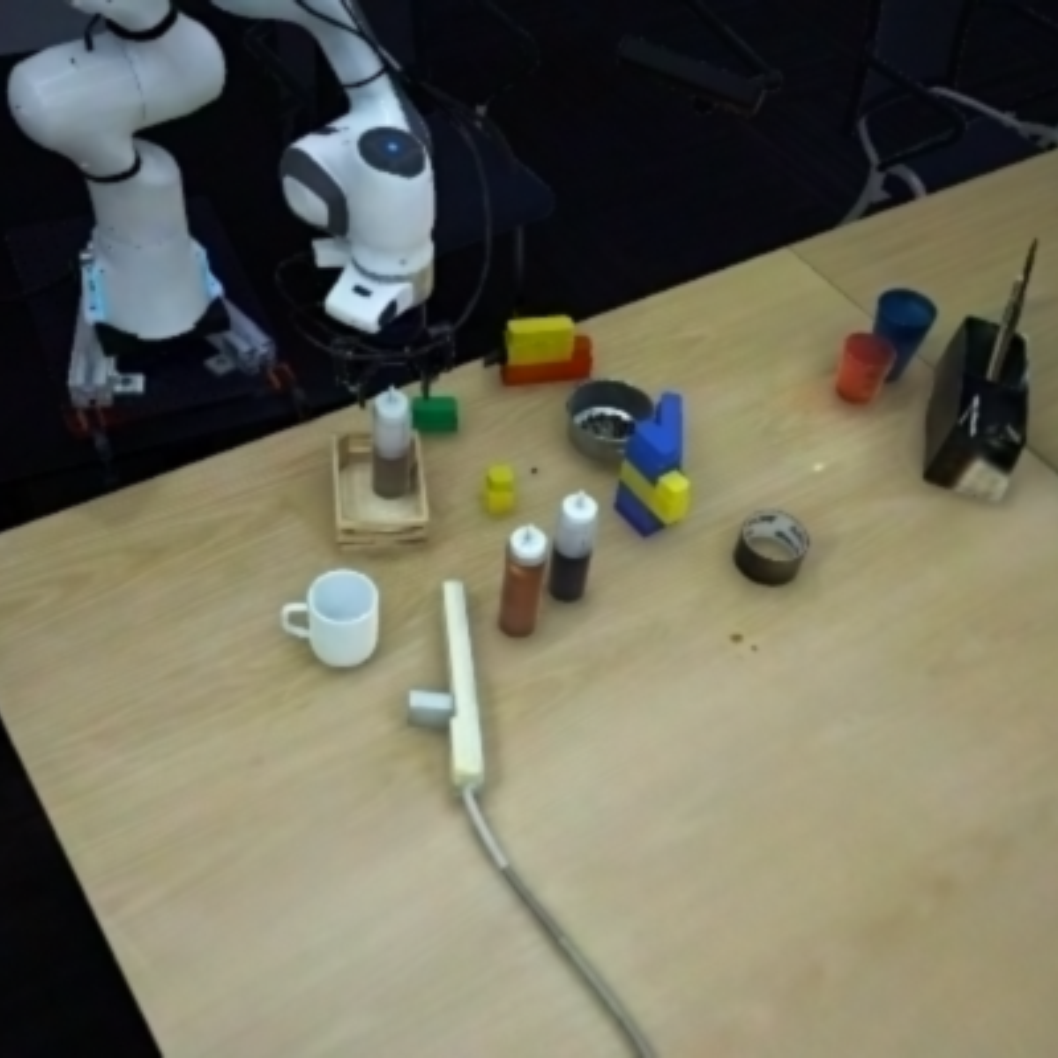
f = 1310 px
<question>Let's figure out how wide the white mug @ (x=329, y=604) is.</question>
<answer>0.1 m</answer>
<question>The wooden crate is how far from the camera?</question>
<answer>1.7 m</answer>
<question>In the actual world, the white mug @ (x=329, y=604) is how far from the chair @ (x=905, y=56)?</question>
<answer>2.2 m</answer>
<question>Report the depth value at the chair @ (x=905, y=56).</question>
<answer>3.0 m</answer>
